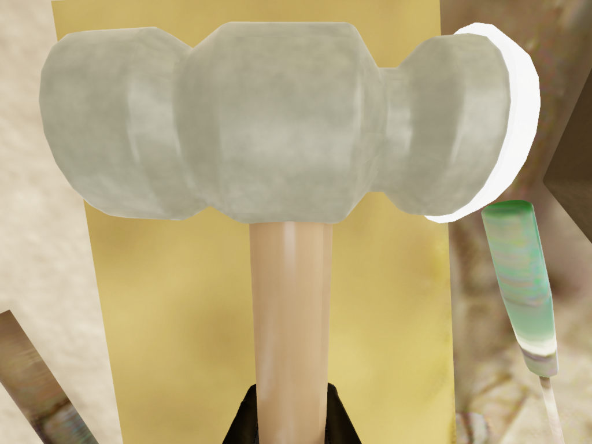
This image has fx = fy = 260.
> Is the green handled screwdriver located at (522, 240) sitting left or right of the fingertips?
right
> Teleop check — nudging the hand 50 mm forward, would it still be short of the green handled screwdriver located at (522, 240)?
no
